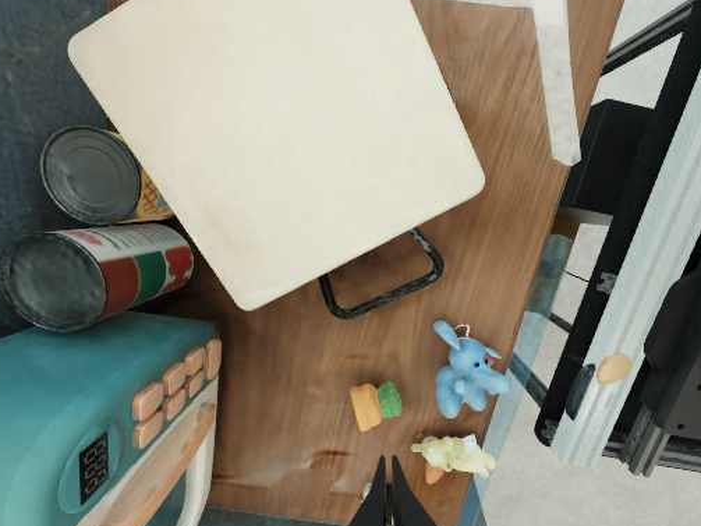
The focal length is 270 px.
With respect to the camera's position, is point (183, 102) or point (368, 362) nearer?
point (183, 102)

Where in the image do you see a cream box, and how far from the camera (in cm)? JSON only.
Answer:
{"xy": [336, 165], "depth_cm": 13.1}

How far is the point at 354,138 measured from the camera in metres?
0.128

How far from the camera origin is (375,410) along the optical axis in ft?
0.777

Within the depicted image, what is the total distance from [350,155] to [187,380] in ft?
0.695

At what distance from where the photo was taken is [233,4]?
121 millimetres

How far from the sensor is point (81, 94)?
222 mm

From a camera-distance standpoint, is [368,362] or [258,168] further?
[368,362]

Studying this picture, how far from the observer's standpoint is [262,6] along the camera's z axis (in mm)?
120

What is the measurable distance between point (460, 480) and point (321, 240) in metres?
0.323

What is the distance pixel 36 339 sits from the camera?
0.660 feet

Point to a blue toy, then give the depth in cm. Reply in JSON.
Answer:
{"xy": [475, 360], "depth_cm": 22.1}

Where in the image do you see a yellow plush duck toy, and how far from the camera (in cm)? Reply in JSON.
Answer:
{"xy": [438, 456], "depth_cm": 25.5}

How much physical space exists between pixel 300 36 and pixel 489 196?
180mm

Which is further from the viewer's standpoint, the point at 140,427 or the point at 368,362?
the point at 368,362

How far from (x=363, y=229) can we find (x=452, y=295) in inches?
5.75

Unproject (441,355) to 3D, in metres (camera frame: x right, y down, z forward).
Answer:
(0.094, 0.091, 0.256)

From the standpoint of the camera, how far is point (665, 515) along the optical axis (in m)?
1.020

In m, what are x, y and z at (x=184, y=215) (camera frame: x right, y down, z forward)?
(-0.081, -0.024, 0.146)

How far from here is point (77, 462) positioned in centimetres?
14.8
